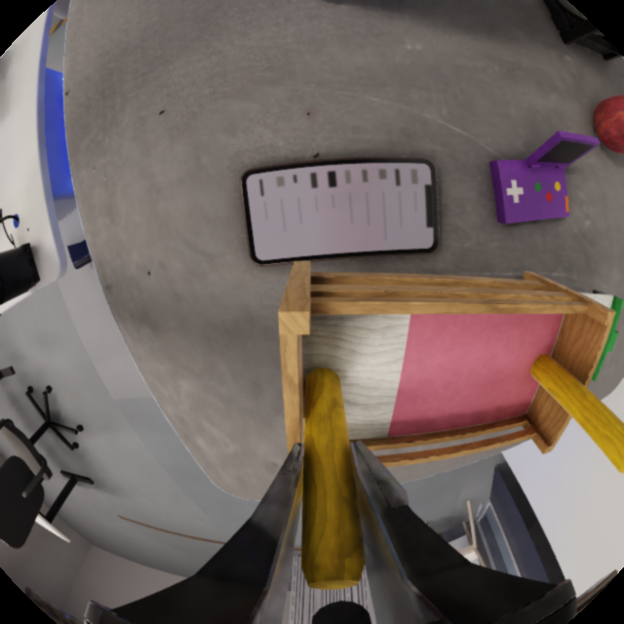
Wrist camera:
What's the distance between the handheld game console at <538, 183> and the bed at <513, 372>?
Estimated: 17.7 centimetres.

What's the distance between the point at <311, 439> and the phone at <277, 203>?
Estimated: 16.8 centimetres.

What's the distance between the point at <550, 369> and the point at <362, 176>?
Estimated: 18.6 centimetres.

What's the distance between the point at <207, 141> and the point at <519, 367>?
Estimated: 28.3 centimetres.

